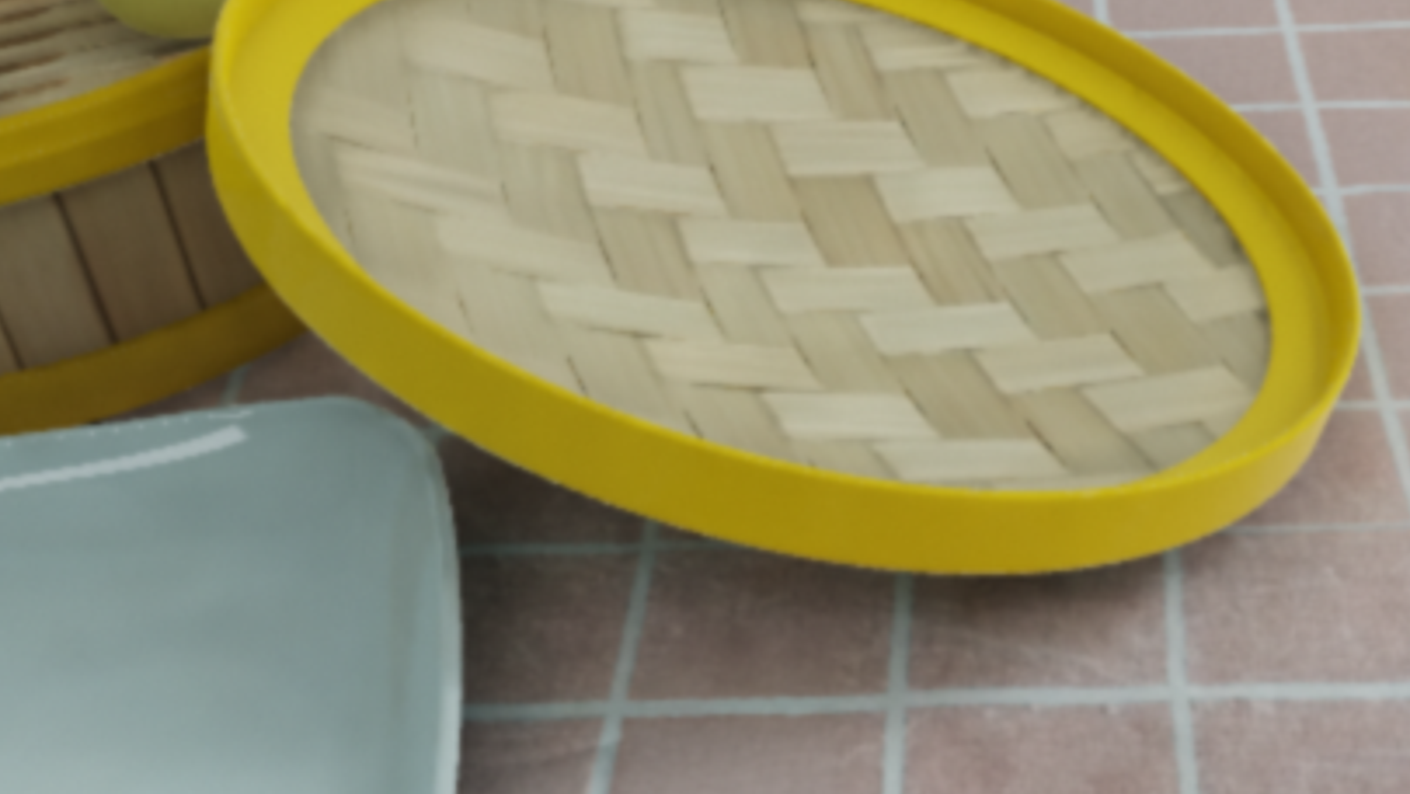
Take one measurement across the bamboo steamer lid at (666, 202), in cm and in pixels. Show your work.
True size ≈ 21.7 cm
Edges: (209, 88), (1350, 373)
Apparent size = √((1350 - 209)² + (373 - 88)²) = 1176 px
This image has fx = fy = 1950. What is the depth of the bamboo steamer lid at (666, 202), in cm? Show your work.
Distance = focal length × true size / apparent size = 1950 × 21.7 / 1176 = 36.0 cm
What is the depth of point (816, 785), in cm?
31.9
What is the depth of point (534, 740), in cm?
33.0
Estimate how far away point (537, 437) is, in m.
0.293
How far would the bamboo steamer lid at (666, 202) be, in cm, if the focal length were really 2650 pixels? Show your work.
Distance = focal length × true size / apparent size = 2650 × 21.7 / 1176 = 48.9 cm
